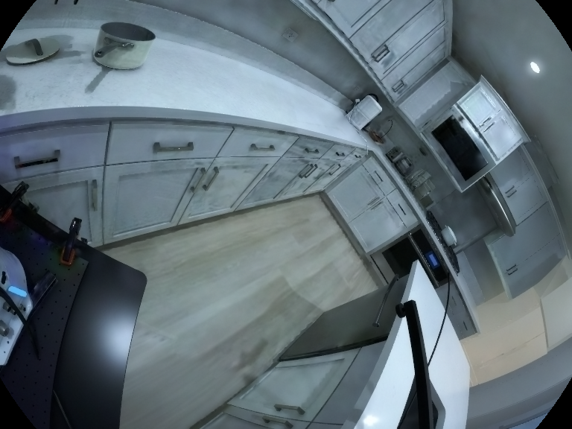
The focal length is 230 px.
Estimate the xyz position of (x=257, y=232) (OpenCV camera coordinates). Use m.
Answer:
(-0.234, 0.149, 1.836)

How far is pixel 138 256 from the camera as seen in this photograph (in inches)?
43.38

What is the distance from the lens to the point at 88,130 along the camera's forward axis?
40.8 centimetres

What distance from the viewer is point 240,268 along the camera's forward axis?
153.5cm

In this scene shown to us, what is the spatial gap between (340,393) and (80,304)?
0.774 m

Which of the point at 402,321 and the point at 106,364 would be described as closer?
the point at 106,364

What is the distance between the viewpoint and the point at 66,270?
0.297 meters

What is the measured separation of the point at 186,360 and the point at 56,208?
0.955 m

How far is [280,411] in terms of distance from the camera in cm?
62.3

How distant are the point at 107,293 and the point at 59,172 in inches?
16.44

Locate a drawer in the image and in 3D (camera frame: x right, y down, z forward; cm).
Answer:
(69,147), at (-58.8, -18.1, 39.7)

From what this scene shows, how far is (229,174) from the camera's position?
1127 millimetres

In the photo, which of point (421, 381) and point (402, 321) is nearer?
point (421, 381)

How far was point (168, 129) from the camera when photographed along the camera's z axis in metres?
0.611

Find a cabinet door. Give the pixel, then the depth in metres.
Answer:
(309, 382), 0.769 metres

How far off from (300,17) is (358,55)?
469 millimetres

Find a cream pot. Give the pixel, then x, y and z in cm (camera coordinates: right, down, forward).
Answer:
(134,45), at (-43.9, -48.8, 42.2)

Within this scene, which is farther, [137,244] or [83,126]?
[137,244]

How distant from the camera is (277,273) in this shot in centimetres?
172.4

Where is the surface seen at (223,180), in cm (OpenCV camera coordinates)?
(-32.6, -17.8, 115.0)
